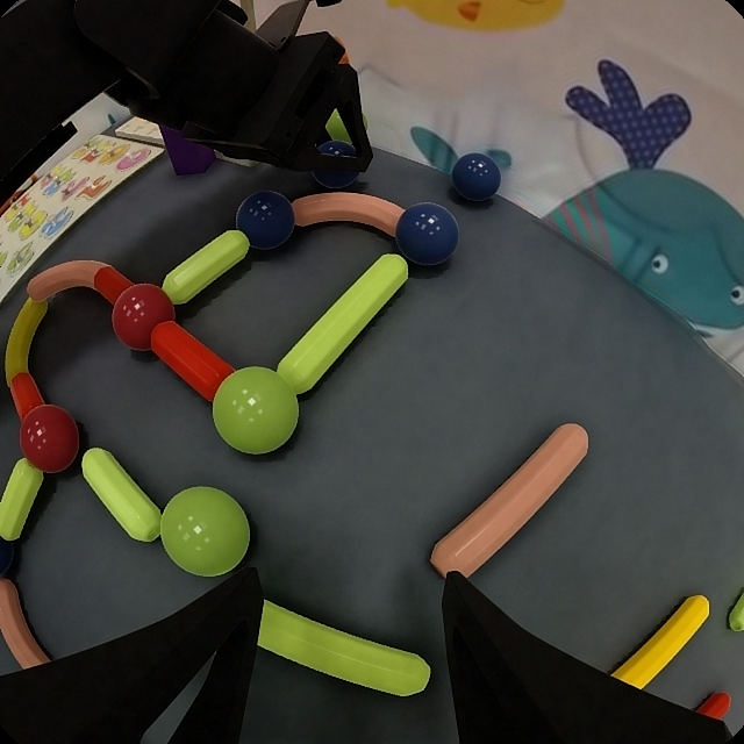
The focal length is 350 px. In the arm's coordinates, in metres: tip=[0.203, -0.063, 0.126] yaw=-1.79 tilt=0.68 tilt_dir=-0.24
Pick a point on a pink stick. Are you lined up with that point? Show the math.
Pink stick: at (564, 449)
Where the gripper would land if it went straight down: (355, 569)
Offset right in the image ≈ 0.088 m
Offset up in the image ≈ 0.044 m
Image right, in the arm's axes = (cos(yaw), sin(yaw)) = (cos(-1.79), sin(-1.79)) = (-0.217, -0.976)
Image up, in the arm's axes = (-sin(yaw), cos(yaw)) = (0.976, -0.217)
Move = offset right × image right + offset up × image up = 0.088 × (-0.217, -0.976) + 0.044 × (0.976, -0.217) = (0.024, -0.095) m
New position = tip + move = (0.203, -0.063) + (0.024, -0.095) = (0.227, -0.158) m
Length of the move = √(0.024² + (-0.095)²) = 0.098 m
Lined up (within 0.02 m)? 0.098 ≥ 0.02, so no
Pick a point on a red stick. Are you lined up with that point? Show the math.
Red stick: at (190, 355)
Where the gripper would land if it went straight down: (355, 569)
Offset right in the image ≈ -0.073 m
Offset up in the image ≈ 0.084 m
Image right, in the arm's axes = (cos(yaw), sin(yaw)) = (cos(-1.79), sin(-1.79)) = (-0.217, -0.976)
Image up, in the arm's axes = (-sin(yaw), cos(yaw)) = (0.976, -0.217)
Move = offset right × image right + offset up × image up = -0.073 × (-0.217, -0.976) + 0.084 × (0.976, -0.217) = (0.098, 0.053) m
New position = tip + move = (0.203, -0.063) + (0.098, 0.053) = (0.301, -0.010) m
Length of the move = √(0.098² + 0.053²) = 0.111 m
Lined up (within 0.02 m)? 0.111 ≥ 0.02, so no
